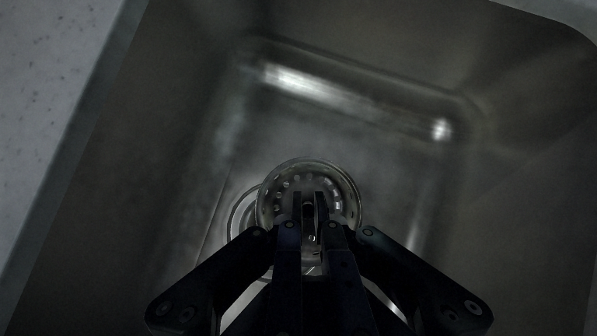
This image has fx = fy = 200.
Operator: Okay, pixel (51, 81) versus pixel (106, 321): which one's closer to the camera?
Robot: pixel (51, 81)
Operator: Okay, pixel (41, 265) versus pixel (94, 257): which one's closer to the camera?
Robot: pixel (41, 265)
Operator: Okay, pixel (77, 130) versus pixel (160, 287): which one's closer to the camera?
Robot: pixel (77, 130)
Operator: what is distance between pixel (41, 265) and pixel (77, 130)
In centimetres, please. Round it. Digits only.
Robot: 8
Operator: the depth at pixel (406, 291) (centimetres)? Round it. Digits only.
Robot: 10
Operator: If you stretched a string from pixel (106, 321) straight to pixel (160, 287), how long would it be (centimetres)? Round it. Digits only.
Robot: 5
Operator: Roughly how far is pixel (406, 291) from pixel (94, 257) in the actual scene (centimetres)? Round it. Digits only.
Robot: 20
